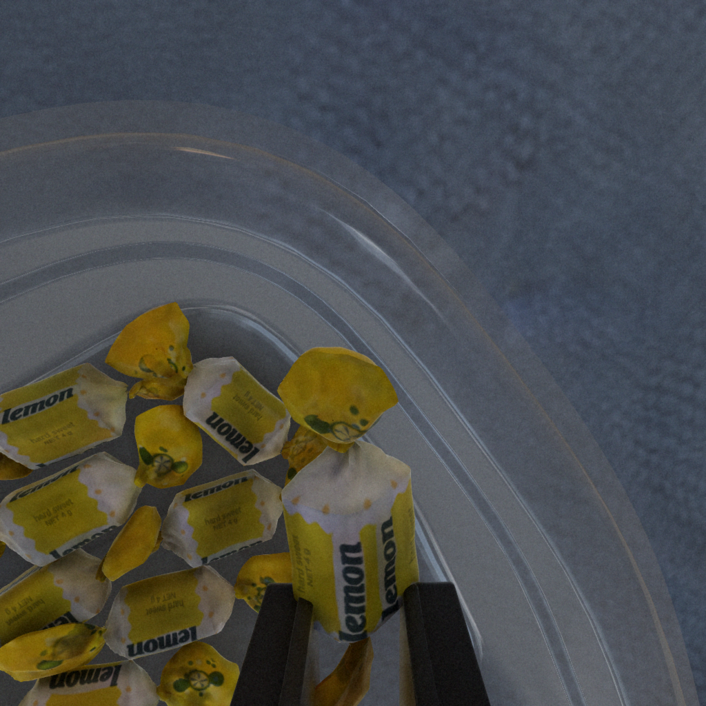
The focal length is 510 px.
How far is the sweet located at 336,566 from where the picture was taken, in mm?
Roughly 59mm
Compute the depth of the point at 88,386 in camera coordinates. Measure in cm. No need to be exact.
Roughly 9cm
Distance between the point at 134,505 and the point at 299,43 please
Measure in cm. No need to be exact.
Roughly 10cm
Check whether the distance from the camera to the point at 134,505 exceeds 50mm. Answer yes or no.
Yes
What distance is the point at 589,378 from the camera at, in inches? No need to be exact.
Roughly 5in
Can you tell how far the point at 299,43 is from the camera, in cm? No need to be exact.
Roughly 10cm
